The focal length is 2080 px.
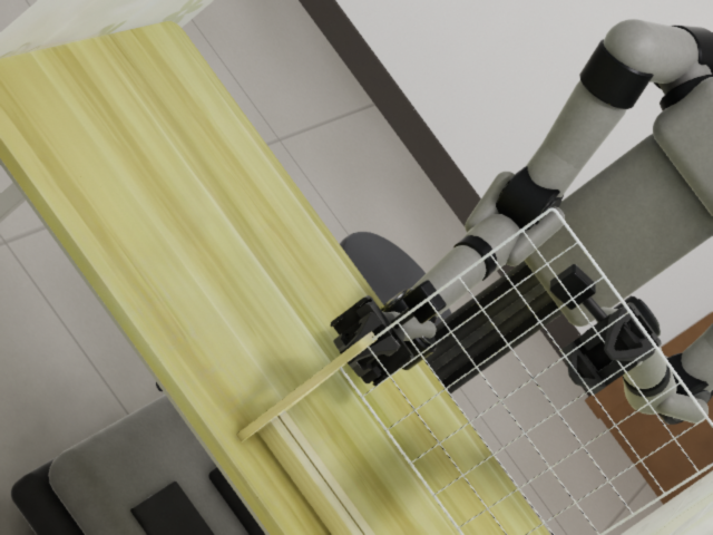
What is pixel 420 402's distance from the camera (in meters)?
3.013

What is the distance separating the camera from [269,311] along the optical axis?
2839 millimetres

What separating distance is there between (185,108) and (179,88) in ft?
0.130

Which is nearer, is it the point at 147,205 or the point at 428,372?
the point at 147,205

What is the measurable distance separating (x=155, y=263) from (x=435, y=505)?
1.731 ft

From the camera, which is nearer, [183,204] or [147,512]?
[183,204]

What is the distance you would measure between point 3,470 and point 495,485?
0.878 metres

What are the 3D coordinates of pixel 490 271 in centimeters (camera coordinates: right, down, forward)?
(18.8, 0.5, 291.5)

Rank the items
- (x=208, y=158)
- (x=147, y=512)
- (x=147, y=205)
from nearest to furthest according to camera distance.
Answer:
(x=147, y=205) → (x=208, y=158) → (x=147, y=512)

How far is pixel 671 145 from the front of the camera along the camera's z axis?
2.931 metres

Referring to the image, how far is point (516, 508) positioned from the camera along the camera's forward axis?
304.5 cm

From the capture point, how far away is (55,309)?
3813mm

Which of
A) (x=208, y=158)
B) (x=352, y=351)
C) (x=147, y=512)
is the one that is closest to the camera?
(x=352, y=351)

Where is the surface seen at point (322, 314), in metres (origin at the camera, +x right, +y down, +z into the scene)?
(-0.048, 0.067, 2.946)

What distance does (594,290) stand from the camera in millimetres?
2535

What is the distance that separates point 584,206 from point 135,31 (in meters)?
0.699

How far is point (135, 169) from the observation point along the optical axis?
2791mm

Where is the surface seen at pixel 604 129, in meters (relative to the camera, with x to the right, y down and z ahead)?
(0.346, -0.192, 2.914)

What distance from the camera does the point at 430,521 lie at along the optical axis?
2837mm

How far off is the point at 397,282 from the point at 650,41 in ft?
3.586

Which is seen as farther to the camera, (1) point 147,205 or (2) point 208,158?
(2) point 208,158

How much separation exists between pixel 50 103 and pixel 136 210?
0.587 feet

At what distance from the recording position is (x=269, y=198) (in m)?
3.028
